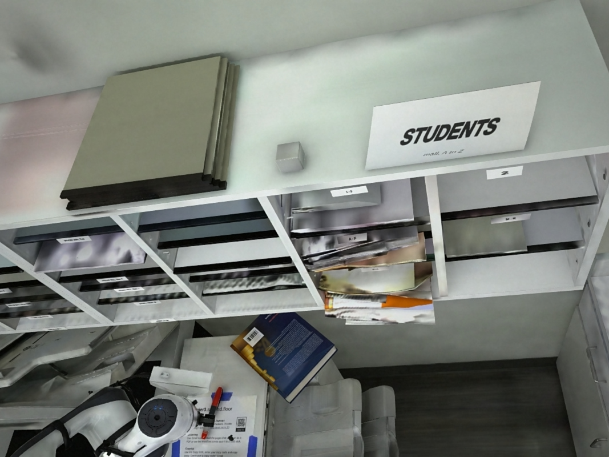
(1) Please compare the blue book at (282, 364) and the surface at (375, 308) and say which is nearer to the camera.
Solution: surface at (375, 308)
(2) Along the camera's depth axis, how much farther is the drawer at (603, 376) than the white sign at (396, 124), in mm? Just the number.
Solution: 796
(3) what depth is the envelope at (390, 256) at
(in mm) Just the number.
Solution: 890
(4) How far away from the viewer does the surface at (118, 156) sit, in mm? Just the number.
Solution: 831
